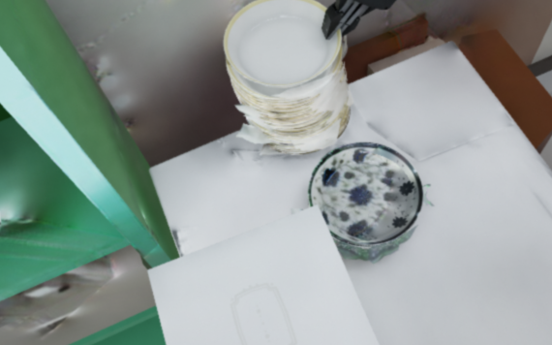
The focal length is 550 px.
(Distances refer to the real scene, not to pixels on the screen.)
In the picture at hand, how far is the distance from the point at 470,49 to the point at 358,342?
3.551 feet

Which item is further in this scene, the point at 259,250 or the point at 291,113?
the point at 291,113

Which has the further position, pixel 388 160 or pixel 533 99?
pixel 533 99

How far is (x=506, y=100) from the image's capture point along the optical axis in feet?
4.31

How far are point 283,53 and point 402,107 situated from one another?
0.29 m

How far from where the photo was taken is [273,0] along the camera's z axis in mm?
912

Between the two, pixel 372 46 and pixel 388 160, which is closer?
pixel 388 160

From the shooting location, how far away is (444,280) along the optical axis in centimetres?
88.5

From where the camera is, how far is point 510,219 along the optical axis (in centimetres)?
92.3

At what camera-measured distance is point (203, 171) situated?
1.03 meters

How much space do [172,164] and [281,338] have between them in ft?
1.91

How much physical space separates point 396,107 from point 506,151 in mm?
213

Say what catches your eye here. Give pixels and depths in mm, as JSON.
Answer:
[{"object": "white plate", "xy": [289, 31], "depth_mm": 912}, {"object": "blue patterned plate", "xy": [369, 182], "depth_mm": 927}]

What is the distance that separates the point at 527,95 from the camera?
131.5 centimetres

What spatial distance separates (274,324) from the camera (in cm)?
53.4

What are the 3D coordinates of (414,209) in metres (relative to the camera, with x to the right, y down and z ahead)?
(0.223, 0.060, 0.879)

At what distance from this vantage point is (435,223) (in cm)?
93.3

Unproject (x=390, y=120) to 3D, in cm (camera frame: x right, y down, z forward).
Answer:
(21.8, -9.9, 104.0)
